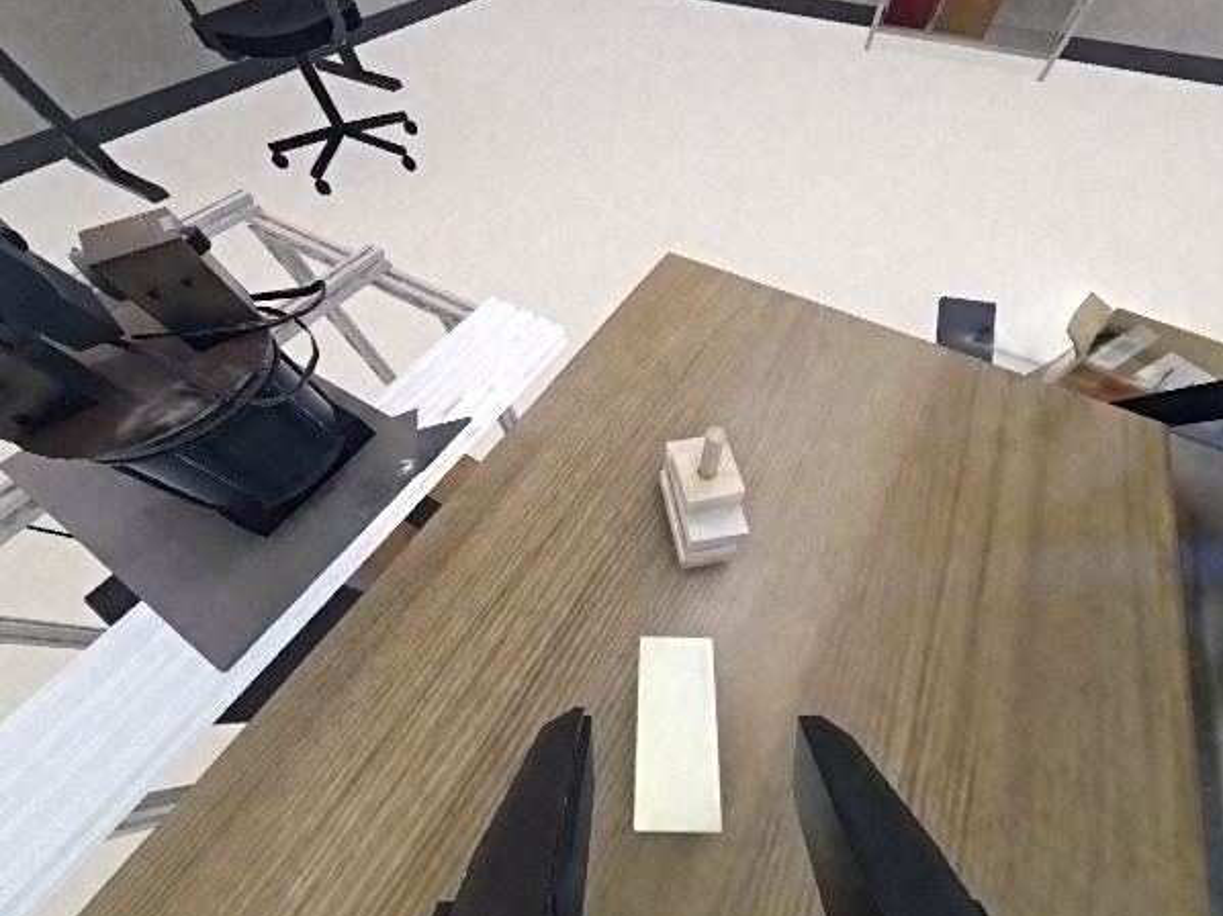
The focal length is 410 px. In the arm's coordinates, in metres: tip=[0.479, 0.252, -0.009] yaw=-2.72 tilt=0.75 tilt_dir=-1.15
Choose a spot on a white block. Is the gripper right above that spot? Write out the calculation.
White block: pixel (704, 526)
Going straight down, the gripper lands at: (682, 732)
Gap right in the image ≈ 0.015 m
Gap up in the image ≈ 0.084 m
Image right, in the arm's axes = (cos(yaw), sin(yaw)) = (cos(-2.72), sin(-2.72)) = (-0.912, -0.409)
Image up, in the arm's axes = (-sin(yaw), cos(yaw)) = (0.409, -0.912)
Move = gap right * image right + gap up * image up = 0.015 * (-0.912, -0.409) + 0.084 * (0.409, -0.912) = (0.021, -0.083) m
Target = tip + move = (0.479, 0.252) + (0.021, -0.083) = (0.500, 0.169) m
Length of the move = sqrt(0.021^2 + (-0.083)^2) = 0.086 m
Lined up (within 0.02 m)? 0.086 >= 0.02, so no
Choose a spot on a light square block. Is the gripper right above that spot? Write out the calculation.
Light square block: pixel (684, 477)
Going straight down, the gripper lands at: (682, 732)
Gap right in the image ≈ 0.005 m
Gap up in the image ≈ 0.104 m
Image right, in the arm's axes = (cos(yaw), sin(yaw)) = (cos(-2.72), sin(-2.72)) = (-0.912, -0.409)
Image up, in the arm's axes = (-sin(yaw), cos(yaw)) = (0.409, -0.912)
Move = gap right * image right + gap up * image up = 0.005 * (-0.912, -0.409) + 0.104 * (0.409, -0.912) = (0.038, -0.097) m
Target = tip + move = (0.479, 0.252) + (0.038, -0.097) = (0.517, 0.155) m
Length of the move = sqrt(0.038^2 + (-0.097)^2) = 0.104 m
Lined up (within 0.02 m)? 0.104 >= 0.02, so no
